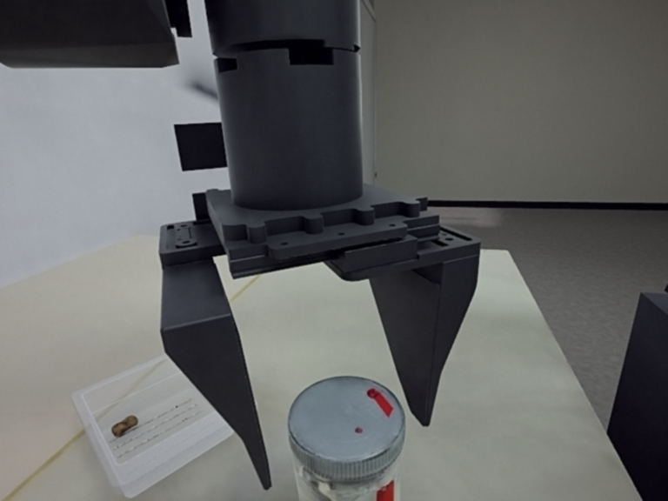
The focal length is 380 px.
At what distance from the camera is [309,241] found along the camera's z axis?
4.81 inches

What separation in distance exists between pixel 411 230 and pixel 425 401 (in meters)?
0.077

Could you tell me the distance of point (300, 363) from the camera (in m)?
0.394

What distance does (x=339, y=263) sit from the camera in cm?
13.4

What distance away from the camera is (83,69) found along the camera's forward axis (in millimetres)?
772

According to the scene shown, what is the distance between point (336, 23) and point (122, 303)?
0.545 m

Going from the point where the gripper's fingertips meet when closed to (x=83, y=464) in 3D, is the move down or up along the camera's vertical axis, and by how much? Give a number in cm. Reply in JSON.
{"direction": "down", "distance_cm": 5.5}

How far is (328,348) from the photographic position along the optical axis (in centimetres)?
41.8

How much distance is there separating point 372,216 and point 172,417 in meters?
0.287

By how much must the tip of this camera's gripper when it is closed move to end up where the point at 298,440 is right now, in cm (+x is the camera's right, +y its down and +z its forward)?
(-1.4, -2.8, 2.7)

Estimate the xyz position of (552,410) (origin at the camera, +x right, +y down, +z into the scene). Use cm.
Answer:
(18.5, 13.5, 31.8)

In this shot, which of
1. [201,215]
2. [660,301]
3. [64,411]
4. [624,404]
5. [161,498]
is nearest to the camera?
[201,215]

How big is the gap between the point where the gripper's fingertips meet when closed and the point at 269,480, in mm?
34

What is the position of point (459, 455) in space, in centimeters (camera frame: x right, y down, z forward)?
(9.3, 15.1, 27.9)

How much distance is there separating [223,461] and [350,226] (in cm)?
23.8

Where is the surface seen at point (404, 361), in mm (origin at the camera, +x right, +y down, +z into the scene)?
(33, 52, 177)

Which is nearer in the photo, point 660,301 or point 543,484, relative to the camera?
point 543,484

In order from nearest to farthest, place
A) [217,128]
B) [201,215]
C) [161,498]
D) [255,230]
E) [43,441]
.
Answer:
[255,230] < [201,215] < [217,128] < [161,498] < [43,441]

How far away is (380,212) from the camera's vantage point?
14.4 centimetres

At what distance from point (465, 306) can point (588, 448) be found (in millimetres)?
222

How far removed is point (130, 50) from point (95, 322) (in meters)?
0.477

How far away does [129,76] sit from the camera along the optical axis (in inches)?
34.98

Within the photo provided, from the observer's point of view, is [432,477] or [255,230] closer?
[255,230]

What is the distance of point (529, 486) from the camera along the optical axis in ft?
0.830

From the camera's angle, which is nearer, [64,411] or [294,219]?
[294,219]

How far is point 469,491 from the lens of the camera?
251mm

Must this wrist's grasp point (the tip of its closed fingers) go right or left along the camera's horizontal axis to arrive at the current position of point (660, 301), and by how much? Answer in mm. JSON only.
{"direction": "right", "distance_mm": 347}
